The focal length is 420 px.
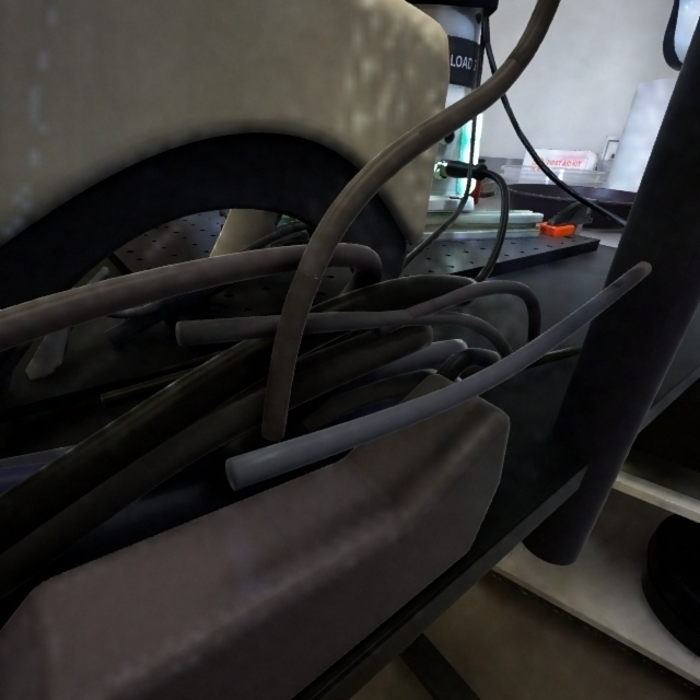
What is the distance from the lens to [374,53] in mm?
151

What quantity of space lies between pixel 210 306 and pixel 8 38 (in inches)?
5.83

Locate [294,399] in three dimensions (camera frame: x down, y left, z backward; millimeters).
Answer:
(11, 12, -90)

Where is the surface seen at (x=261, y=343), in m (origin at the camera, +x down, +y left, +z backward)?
(-0.001, 0.018, -0.084)

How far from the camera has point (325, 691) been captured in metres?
0.088

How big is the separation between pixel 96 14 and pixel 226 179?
54mm

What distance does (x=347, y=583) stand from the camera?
0.258ft

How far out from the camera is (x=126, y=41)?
0.380 ft

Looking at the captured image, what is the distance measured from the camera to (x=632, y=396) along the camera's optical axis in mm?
141

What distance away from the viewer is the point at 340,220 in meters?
0.073

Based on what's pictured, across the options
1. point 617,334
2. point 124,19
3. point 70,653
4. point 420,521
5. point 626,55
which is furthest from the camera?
point 626,55

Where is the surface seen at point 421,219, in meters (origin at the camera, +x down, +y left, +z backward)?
(-0.052, -0.029, -0.166)

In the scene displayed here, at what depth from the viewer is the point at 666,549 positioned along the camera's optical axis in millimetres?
930

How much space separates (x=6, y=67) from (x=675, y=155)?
6.86 inches

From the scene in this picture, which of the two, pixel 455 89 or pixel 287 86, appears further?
pixel 455 89

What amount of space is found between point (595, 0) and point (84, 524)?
1616 millimetres

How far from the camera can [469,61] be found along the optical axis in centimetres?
38.3

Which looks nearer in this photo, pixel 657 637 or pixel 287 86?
pixel 287 86

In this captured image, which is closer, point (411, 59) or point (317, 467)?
point (317, 467)

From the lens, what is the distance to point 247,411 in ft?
0.277

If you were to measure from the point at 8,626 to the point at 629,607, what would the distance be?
1241 mm

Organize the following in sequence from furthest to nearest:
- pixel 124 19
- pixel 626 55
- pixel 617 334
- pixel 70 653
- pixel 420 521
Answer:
pixel 626 55
pixel 617 334
pixel 124 19
pixel 420 521
pixel 70 653
